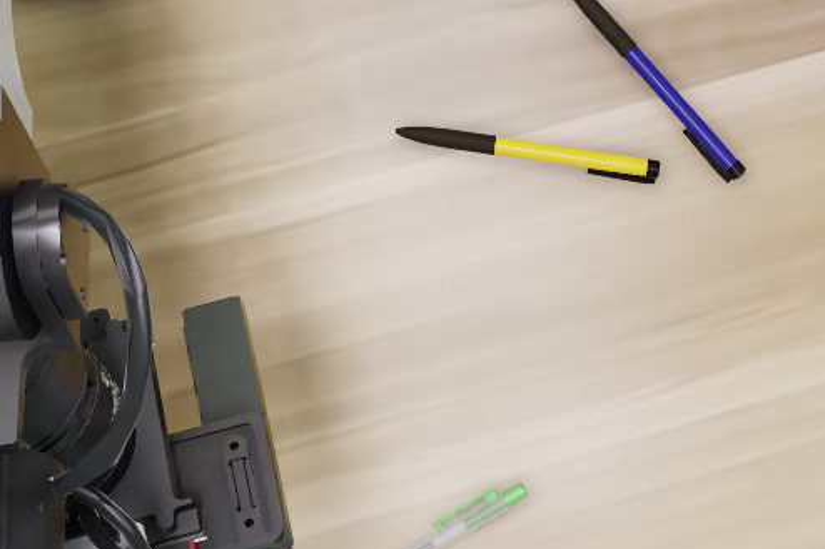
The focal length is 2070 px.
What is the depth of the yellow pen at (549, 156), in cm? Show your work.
Actual span ≈ 14.6 cm
Edge pixels: (396, 133), (660, 173)
Span in the image = √((660 - 396)² + (173 - 133)²) = 267 px
Distance from the camera = focal length × actual span / span in the image = 2070 × 14.6 / 267 = 113.2 cm
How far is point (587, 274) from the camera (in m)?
1.144
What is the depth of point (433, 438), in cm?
113.9
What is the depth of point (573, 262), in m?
1.144
